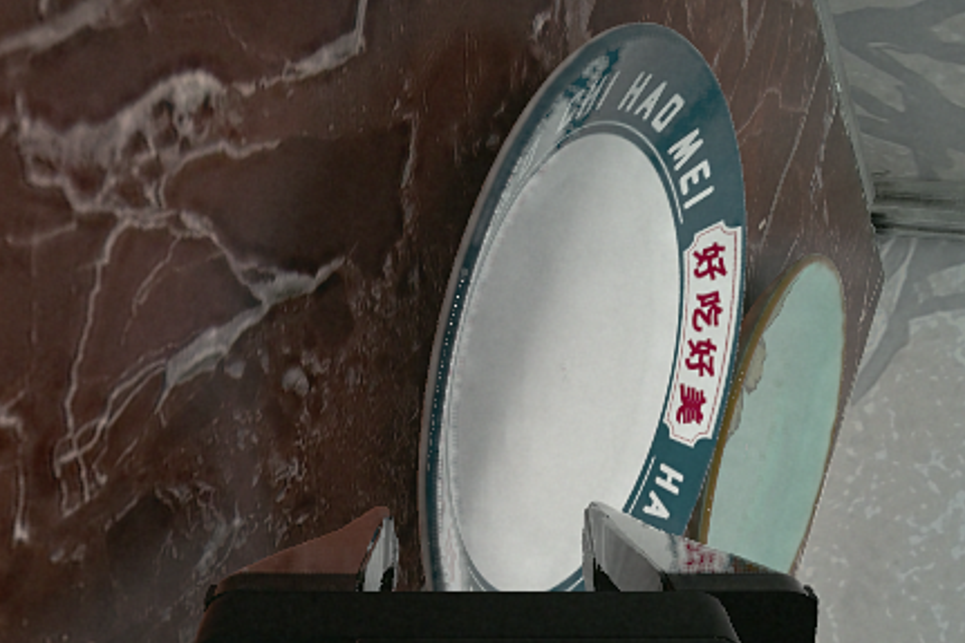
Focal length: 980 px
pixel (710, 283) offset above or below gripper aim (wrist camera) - Up 0.8 cm.
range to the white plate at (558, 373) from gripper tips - 10.5 cm.
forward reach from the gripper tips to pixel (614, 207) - 12.9 cm.
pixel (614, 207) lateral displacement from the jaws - Right 4.6 cm.
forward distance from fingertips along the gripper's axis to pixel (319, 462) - 2.4 cm.
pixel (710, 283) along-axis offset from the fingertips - 16.7 cm.
